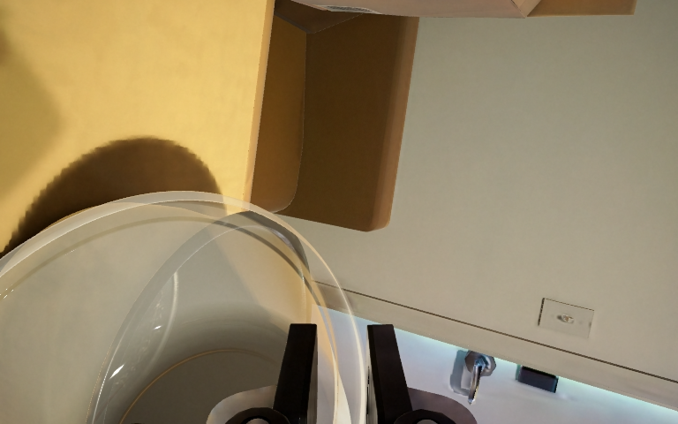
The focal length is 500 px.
Looking at this photo, is the spot at pixel (359, 102) or the spot at pixel (396, 375) farther from where the picture was taken? The spot at pixel (359, 102)
depth of the spot at pixel (394, 38)
I need it in mm. 1172 mm
what depth is the spot at pixel (329, 168) at
I need it in mm. 1260 mm
what is distance between the spot at pixel (396, 375) and the spot at pixel (650, 382)
I need it in mm. 1238 mm
Depth order question: does the spot at pixel (637, 389) come after the spot at pixel (432, 9) going away from the camera? Reply YES or NO. YES
How much distance lies between the spot at pixel (637, 389) and the spot at pixel (329, 168), point to point (mm)? 865 mm
